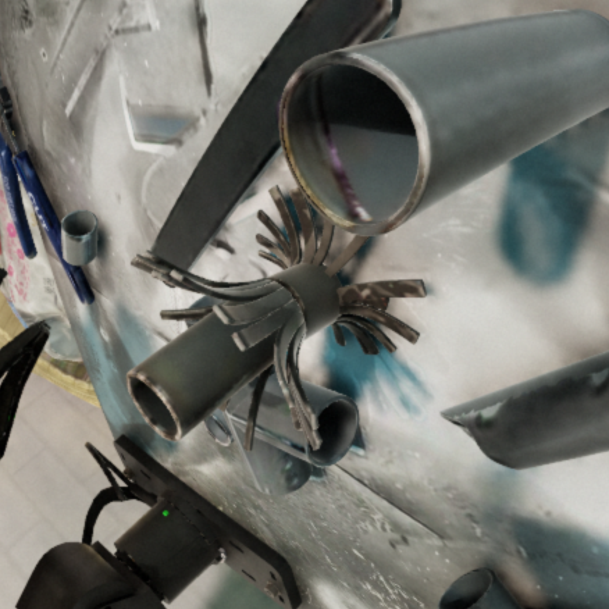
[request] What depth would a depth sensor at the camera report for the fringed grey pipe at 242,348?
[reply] 12.8 cm
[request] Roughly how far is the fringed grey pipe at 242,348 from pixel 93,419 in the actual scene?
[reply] 86.5 cm
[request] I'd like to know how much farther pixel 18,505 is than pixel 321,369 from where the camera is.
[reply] 56.9 cm
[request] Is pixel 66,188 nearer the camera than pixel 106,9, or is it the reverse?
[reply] Pixel 106,9
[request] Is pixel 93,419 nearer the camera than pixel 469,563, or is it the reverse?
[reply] Pixel 469,563
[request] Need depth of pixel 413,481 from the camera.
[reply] 22.0 cm
